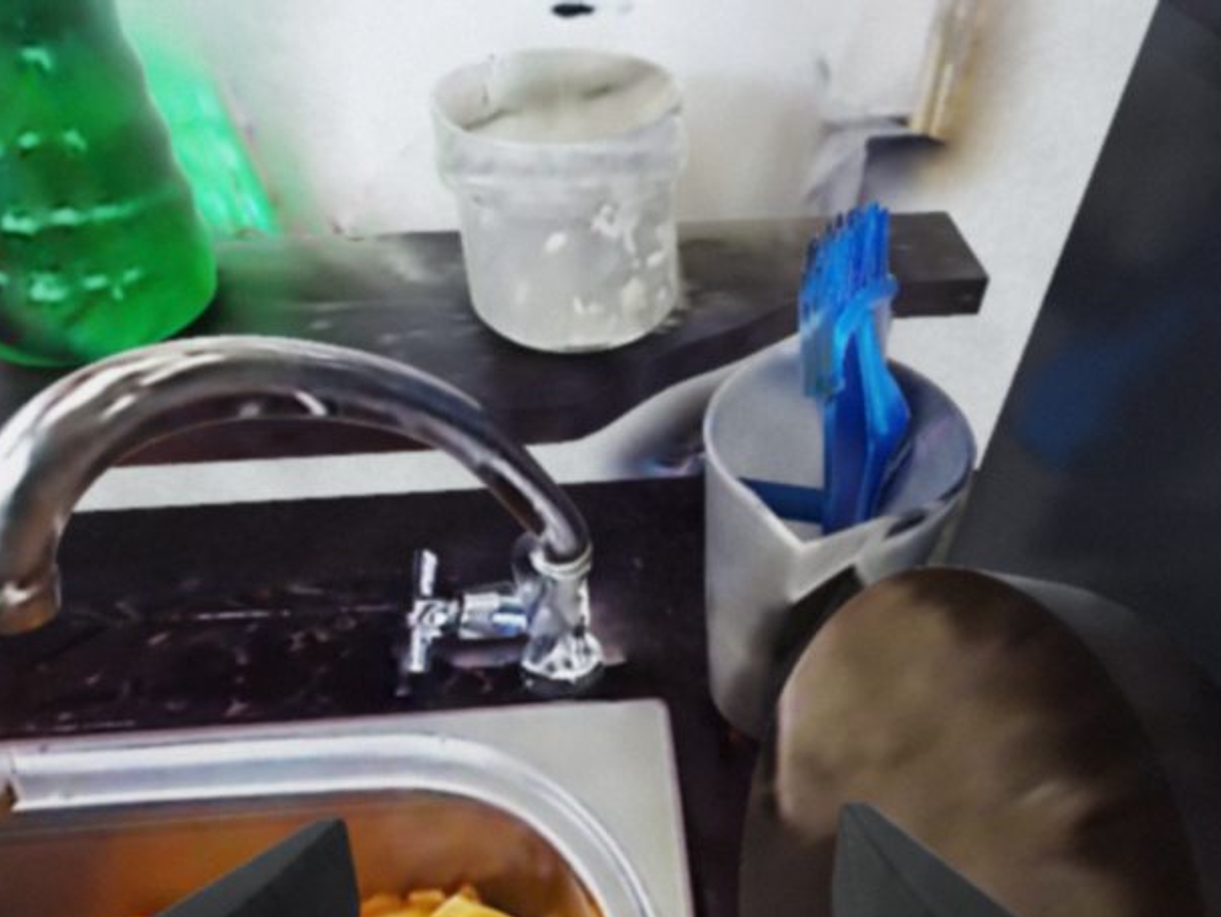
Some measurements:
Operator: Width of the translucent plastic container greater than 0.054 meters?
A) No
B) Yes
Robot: B) Yes
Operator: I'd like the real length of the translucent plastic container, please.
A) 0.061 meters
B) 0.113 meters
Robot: B) 0.113 meters
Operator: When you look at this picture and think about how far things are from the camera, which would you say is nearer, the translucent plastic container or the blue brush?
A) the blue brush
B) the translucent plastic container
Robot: A) the blue brush
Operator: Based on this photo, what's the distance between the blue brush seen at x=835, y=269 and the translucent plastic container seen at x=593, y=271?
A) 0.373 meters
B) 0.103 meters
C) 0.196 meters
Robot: B) 0.103 meters
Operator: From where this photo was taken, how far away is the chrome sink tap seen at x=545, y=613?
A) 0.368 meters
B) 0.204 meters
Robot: A) 0.368 meters
